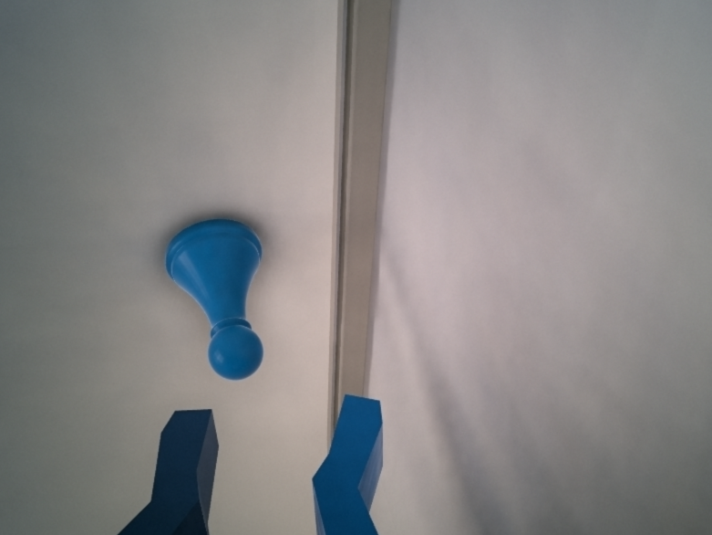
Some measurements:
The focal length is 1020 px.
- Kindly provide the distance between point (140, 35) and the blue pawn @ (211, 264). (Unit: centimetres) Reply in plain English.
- Around 3.7 centimeters.
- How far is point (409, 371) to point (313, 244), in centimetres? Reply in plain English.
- Close to 2.5 centimeters.
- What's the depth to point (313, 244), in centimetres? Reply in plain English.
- Its depth is about 16.1 centimeters.
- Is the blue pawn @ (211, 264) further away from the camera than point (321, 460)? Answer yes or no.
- no
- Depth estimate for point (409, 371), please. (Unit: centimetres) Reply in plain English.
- 15.9 centimeters.
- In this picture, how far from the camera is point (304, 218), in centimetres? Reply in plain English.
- Roughly 15.6 centimeters.
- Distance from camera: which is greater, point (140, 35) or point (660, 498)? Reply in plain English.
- Point (140, 35) is further.
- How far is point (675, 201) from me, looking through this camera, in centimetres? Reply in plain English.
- Somewhere near 7.0 centimeters.
